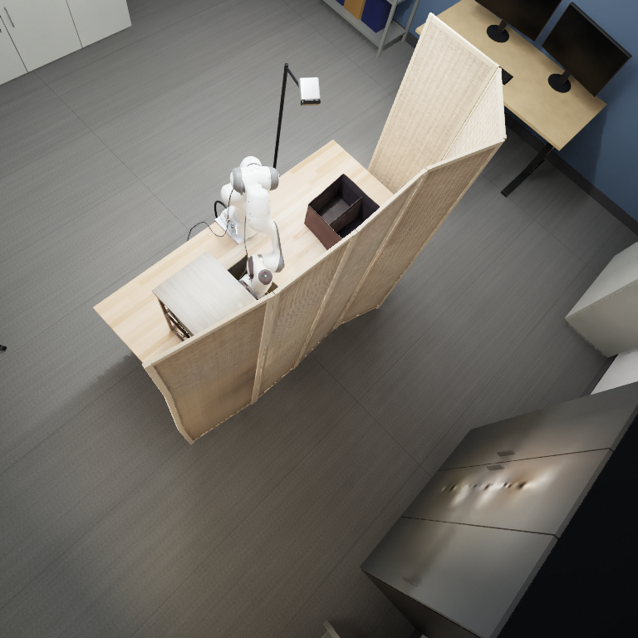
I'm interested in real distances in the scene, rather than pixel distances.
- line length the spot at 293,467 to the spot at 37,406: 1.66 m
- line length the spot at 105,483 to the spot at 17,333: 1.16 m
- line length the spot at 451,281 to the spot at 129,255: 2.50 m
- depth offset the spot at 129,255 relative to the spot at 37,406: 0.47 m
- the spot at 293,467 distance to camera: 2.99 m
- nearer item, the spot at 17,333 vs the spot at 451,281: The spot at 17,333
